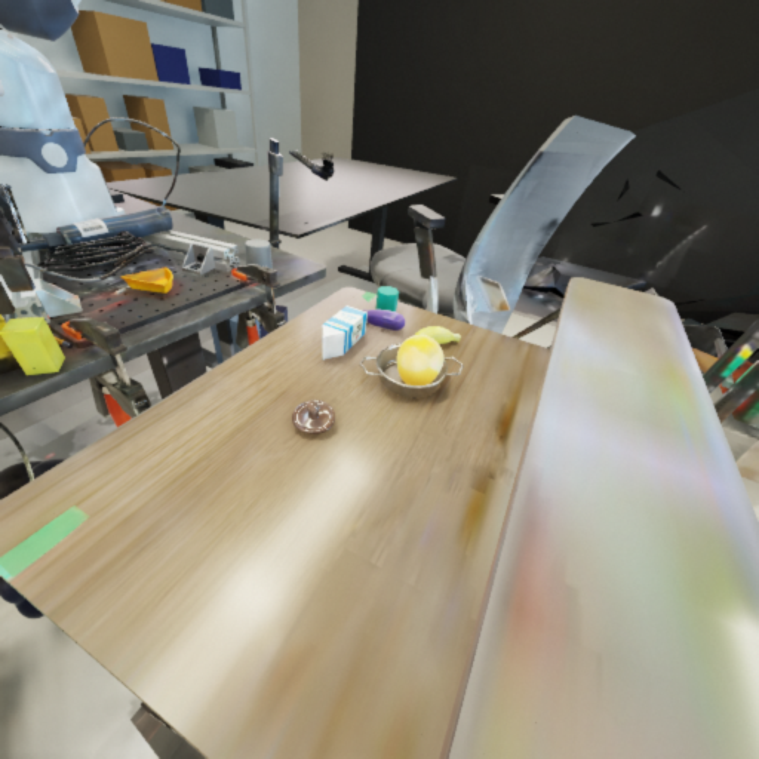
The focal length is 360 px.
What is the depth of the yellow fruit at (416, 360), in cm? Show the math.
Physical size ~ 6.1 cm
Opposite edges: (397, 360), (443, 360)
Apparent size = 443 - 397 = 46 px
Depth = focal length * physical size / apparent size = 360 * 6.1 / 46 = 47.7 cm
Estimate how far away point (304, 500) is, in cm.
35.2
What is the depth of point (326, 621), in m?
0.273
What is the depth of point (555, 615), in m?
0.167
